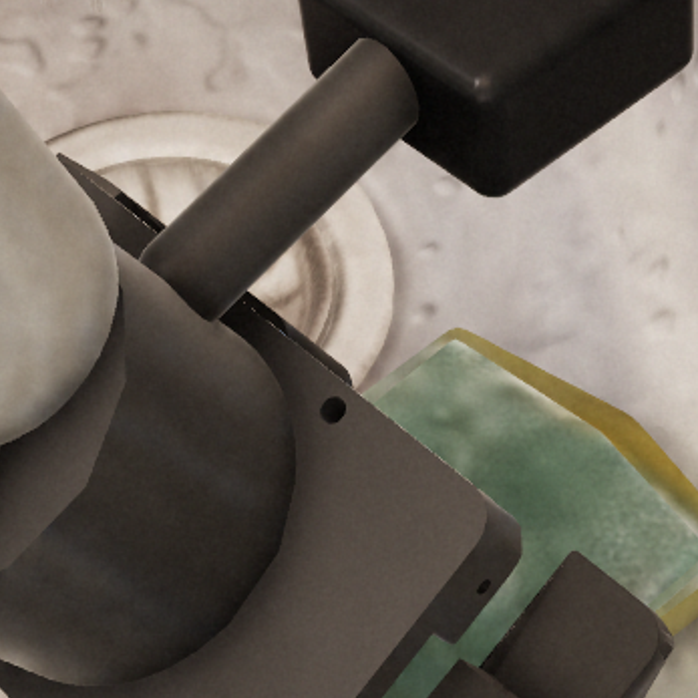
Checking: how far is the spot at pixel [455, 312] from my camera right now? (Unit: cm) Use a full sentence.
The spot at pixel [455, 312] appears at a camera distance of 50.1 centimetres.
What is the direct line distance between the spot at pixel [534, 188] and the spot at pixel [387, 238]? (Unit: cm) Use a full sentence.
The spot at pixel [534, 188] and the spot at pixel [387, 238] sit about 3.4 centimetres from each other.
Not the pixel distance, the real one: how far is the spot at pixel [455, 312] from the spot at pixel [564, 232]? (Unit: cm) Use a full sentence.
The real-world distance between the spot at pixel [455, 312] and the spot at pixel [564, 232] is approximately 2.9 centimetres.
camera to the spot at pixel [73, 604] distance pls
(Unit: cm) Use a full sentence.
The camera is separated from the spot at pixel [73, 604] by 30.2 centimetres.
